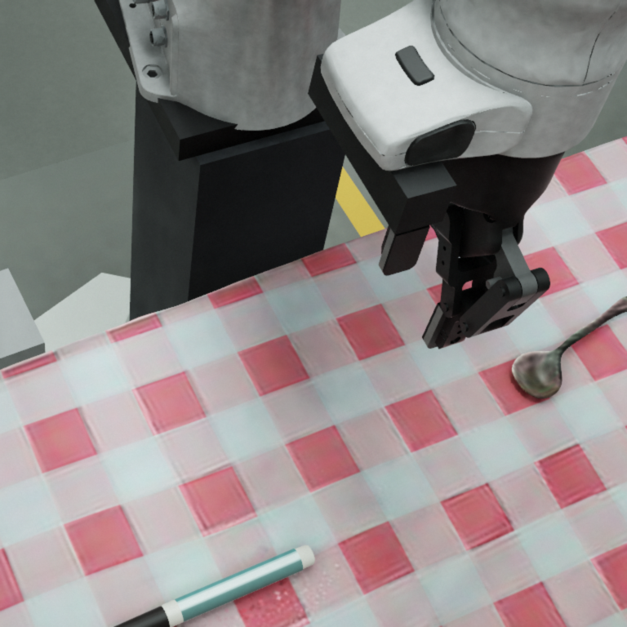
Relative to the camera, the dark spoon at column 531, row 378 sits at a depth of 99 cm.
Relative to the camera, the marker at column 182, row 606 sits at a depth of 84 cm.
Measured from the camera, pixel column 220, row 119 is 106 cm away.
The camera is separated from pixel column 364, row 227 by 191 cm.
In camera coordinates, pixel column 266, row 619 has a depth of 86 cm.
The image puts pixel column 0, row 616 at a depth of 84 cm.
